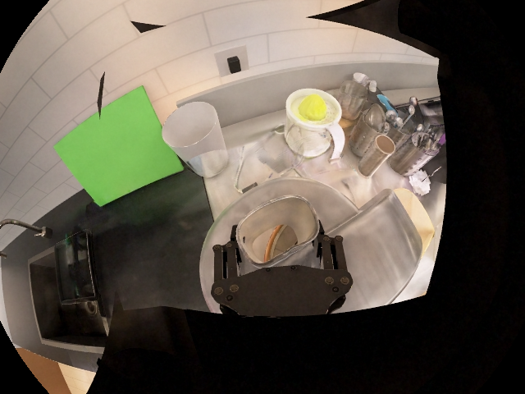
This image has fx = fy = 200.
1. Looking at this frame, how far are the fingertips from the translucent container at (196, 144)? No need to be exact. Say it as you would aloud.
Thirteen inches.
